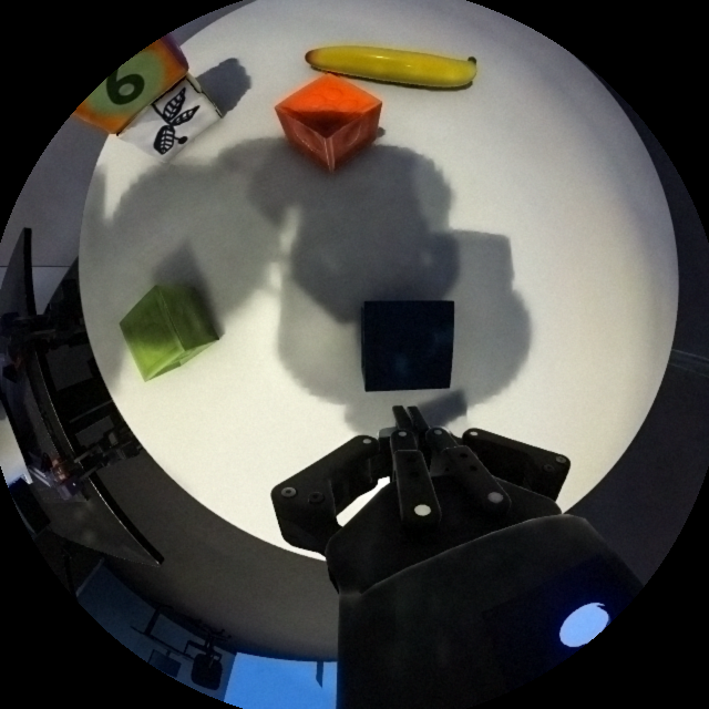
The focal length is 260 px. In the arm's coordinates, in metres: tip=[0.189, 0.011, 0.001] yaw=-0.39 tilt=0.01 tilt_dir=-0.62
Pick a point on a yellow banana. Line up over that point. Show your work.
Yellow banana: pixel (415, 71)
Going straight down, the gripper lands at: (393, 396)
Gap right in the picture ≈ 0.029 m
Gap up in the picture ≈ 0.301 m
Picture right, in the arm's axes = (cos(yaw), sin(yaw)) = (cos(-0.39), sin(-0.39)) = (0.925, -0.380)
Picture up, in the arm's axes = (-sin(yaw), cos(yaw)) = (0.380, 0.925)
Move = gap right × picture right + gap up × picture up = 0.029 × (0.925, -0.380) + 0.301 × (0.380, 0.925) = (0.141, 0.267) m
Goal = tip + move = (0.189, 0.011) + (0.141, 0.267) = (0.330, 0.278) m
Length of the move = √(0.141² + 0.267²) = 0.302 m
Lined up before moving (within 0.02 m)? 0.302 ≥ 0.02, so no
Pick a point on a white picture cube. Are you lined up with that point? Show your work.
White picture cube: pixel (188, 117)
Going straight down, the gripper lands at: (393, 396)
Gap right in the picture ≈ -0.178 m
Gap up in the picture ≈ 0.264 m
Picture right, in the arm's axes = (cos(yaw), sin(yaw)) = (cos(-0.39), sin(-0.39)) = (0.925, -0.380)
Picture up, in the arm's axes = (-sin(yaw), cos(yaw)) = (0.380, 0.925)
Move = gap right × picture right + gap up × picture up = -0.178 × (0.925, -0.380) + 0.264 × (0.380, 0.925) = (-0.064, 0.312) m
Goal = tip + move = (0.189, 0.011) + (-0.064, 0.312) = (0.125, 0.323) m
Length of the move = √((-0.064)² + 0.312²) = 0.318 m
Lined up (within 0.02 m)? 0.318 ≥ 0.02, so no
